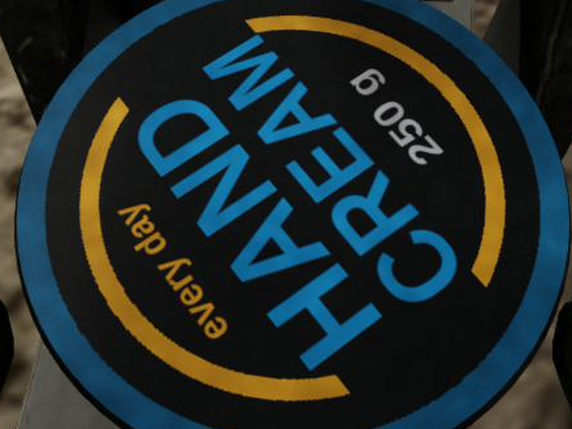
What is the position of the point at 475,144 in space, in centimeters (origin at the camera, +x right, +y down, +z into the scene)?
(3.0, -1.1, 12.2)

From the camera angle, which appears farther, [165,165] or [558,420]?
[558,420]

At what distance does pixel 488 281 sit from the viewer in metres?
0.11

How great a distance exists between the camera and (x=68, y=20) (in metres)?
0.14

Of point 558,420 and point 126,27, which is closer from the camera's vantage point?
point 126,27

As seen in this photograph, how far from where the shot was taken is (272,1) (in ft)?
0.44

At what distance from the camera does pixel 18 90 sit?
0.808 ft

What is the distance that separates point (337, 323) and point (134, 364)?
0.03 meters

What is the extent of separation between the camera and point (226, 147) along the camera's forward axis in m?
0.12

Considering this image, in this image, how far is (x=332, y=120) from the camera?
12.4cm

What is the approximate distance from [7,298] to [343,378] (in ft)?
0.47

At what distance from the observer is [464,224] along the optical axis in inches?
4.58

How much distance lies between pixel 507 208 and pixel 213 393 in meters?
0.05

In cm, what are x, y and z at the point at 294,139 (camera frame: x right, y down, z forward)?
(0.1, -1.2, 12.2)

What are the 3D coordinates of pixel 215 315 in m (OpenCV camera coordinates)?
(-0.010, 0.015, 0.111)

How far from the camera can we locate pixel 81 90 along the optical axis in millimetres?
126

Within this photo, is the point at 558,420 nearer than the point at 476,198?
No

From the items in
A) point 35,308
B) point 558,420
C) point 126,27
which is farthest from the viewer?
point 558,420

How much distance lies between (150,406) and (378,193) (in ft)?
0.15

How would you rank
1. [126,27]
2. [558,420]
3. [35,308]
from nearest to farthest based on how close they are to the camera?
1. [35,308]
2. [126,27]
3. [558,420]

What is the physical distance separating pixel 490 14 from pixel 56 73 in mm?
167

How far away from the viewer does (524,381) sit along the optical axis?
212 mm

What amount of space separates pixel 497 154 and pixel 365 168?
0.02 meters
